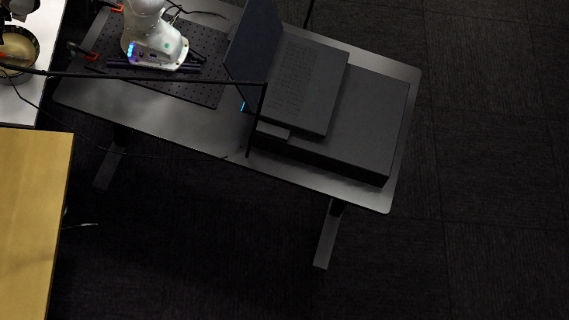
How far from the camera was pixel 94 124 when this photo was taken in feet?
10.141

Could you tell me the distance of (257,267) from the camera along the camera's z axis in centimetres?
292.3

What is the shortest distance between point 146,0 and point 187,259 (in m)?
1.254

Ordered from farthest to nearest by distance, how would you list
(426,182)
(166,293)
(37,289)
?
(426,182) > (166,293) > (37,289)

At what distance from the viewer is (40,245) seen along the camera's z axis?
2079mm

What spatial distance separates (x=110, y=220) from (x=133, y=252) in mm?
166

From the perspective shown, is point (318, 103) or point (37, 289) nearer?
point (37, 289)

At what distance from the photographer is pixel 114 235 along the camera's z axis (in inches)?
113.53

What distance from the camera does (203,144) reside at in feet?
7.399

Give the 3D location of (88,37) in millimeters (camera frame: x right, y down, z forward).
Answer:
(-662, -412, 2364)

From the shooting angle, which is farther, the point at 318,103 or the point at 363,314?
the point at 363,314

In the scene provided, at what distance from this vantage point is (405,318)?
2.931 meters

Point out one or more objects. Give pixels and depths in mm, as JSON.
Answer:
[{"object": "laptop", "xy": [257, 51], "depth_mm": 2165}]

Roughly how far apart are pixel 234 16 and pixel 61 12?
2.016ft

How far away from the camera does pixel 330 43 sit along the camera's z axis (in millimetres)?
2519

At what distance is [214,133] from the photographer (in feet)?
7.478

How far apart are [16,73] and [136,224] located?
2.986ft

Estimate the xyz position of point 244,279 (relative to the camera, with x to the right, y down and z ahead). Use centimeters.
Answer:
(-16.1, 48.5, 289.2)
